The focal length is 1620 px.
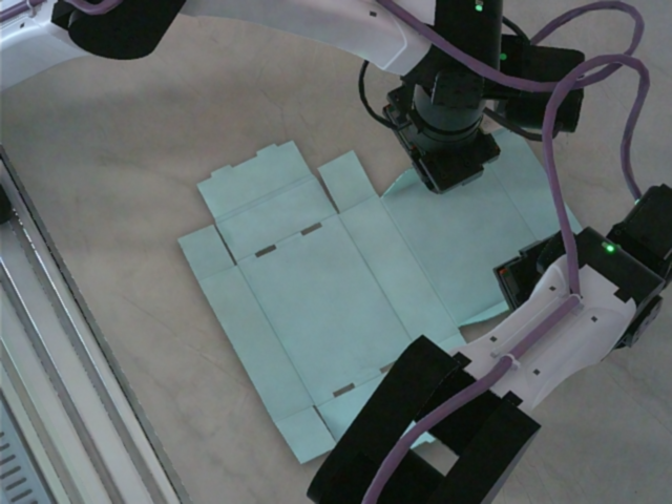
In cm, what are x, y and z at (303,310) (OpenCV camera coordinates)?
(-2.8, 5.0, 139.3)

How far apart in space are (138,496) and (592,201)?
0.47m

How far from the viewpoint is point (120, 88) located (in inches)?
58.41

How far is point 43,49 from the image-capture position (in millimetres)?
1213

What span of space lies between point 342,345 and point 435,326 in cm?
8.1

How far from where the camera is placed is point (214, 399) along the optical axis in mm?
1369

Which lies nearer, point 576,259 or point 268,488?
point 576,259

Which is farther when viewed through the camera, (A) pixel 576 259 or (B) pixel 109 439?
(B) pixel 109 439

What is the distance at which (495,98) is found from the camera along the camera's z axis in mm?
1231

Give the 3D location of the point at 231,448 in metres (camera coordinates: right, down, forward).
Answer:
(-0.087, 0.164, 1.352)

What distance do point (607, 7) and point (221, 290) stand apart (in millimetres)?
404

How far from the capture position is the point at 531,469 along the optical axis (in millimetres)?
1339

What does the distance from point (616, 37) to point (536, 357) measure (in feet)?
1.90

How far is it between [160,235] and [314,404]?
20.9cm

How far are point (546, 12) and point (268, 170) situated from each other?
30.3cm

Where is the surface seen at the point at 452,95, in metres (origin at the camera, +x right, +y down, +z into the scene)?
(0.086, -0.116, 1.195)

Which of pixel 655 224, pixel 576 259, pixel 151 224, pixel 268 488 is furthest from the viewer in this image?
pixel 151 224

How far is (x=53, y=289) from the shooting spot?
1.42 metres

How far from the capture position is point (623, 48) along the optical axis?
58.51 inches

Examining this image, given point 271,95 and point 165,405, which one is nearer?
point 165,405

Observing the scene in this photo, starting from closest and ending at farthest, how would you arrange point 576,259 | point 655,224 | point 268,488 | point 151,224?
1. point 576,259
2. point 655,224
3. point 268,488
4. point 151,224

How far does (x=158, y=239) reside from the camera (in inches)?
56.13

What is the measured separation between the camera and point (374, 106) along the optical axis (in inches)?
57.88
